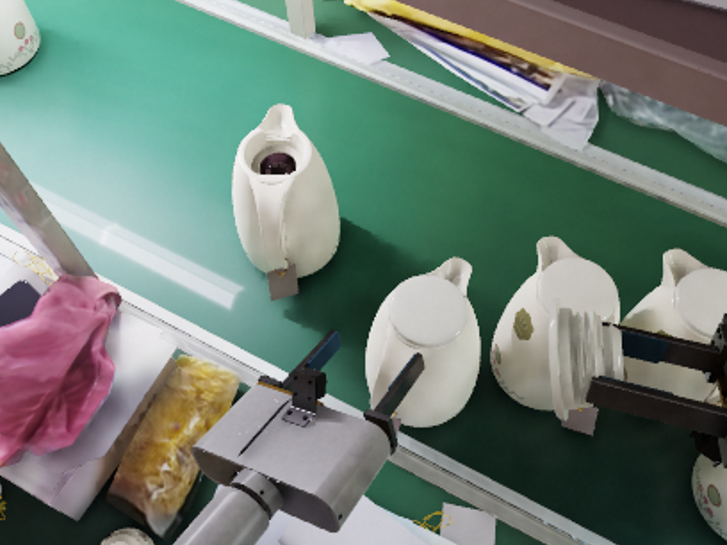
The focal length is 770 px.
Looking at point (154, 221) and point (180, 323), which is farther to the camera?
point (154, 221)

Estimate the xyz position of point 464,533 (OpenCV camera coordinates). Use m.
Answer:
(0.121, 0.314, 0.919)

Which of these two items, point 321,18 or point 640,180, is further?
point 321,18

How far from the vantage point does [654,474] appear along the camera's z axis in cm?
94.9

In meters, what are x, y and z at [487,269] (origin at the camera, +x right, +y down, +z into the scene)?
(0.177, -0.004, 1.091)

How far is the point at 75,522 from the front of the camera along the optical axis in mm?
936

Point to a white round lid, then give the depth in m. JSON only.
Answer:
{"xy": [571, 366], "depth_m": 0.504}

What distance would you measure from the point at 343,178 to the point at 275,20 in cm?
34.7

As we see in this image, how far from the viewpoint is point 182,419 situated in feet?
3.09

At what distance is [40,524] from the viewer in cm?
93.6

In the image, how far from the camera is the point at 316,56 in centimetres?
128.3

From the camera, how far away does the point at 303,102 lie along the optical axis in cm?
124.3

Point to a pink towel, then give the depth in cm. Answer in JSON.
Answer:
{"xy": [34, 371], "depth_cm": 82.7}

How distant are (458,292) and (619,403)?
345 millimetres

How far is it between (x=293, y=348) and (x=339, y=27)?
59.7 centimetres

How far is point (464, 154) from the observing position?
1.19 meters

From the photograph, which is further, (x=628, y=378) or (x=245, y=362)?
(x=245, y=362)

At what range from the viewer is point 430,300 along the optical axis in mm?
830

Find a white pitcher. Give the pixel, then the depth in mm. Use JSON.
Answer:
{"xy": [285, 219], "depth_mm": 960}

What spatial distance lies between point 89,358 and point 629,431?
669 mm
